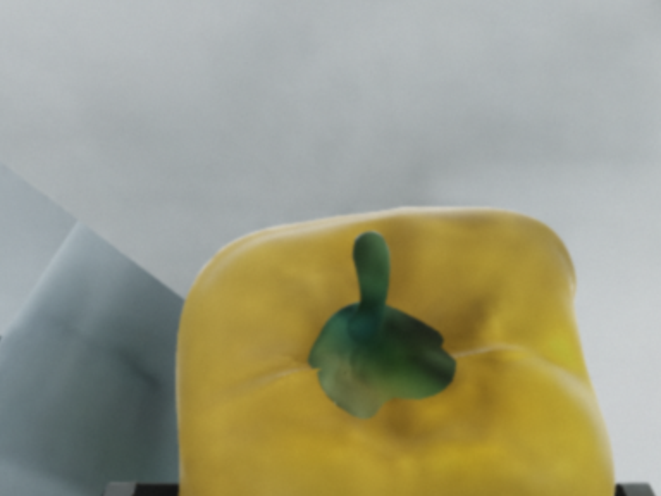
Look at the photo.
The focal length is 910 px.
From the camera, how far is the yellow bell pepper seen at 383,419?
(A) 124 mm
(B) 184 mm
(A) 124 mm
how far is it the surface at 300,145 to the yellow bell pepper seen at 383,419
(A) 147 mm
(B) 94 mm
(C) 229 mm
(A) 147 mm
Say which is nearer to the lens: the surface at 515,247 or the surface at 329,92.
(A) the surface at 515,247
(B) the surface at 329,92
(A) the surface at 515,247
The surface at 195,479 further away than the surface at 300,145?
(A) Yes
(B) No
(B) No
